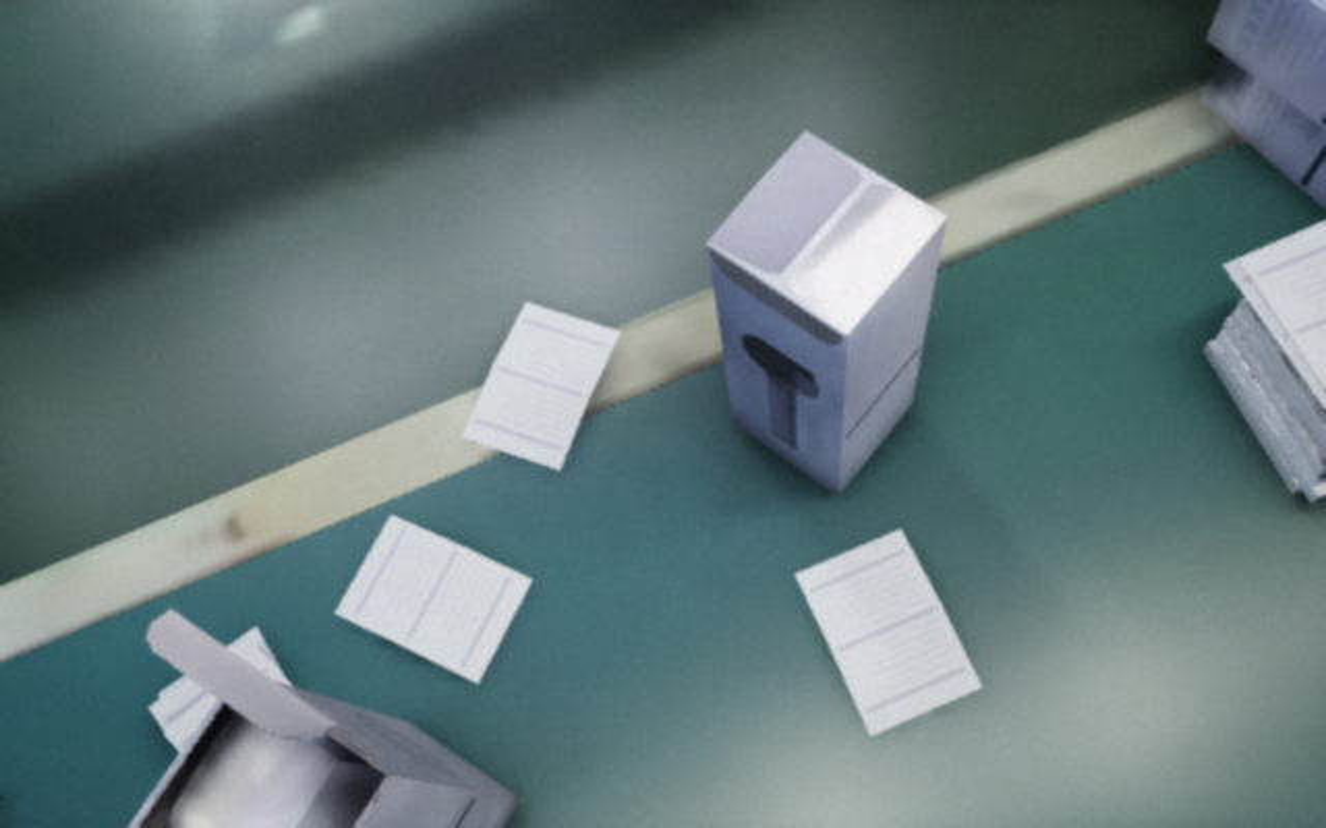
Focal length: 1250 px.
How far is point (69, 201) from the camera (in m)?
0.753
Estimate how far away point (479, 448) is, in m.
0.660
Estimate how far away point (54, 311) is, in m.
0.724
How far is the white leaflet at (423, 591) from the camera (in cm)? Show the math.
Real size ≈ 8.3 cm
Edges: (364, 562), (505, 632)
Size in pixels = √((505 - 364)² + (632 - 562)²) = 157 px
Depth = focal length × real size / size in pixels = 1250 × 8.3 / 157 = 66.1 cm
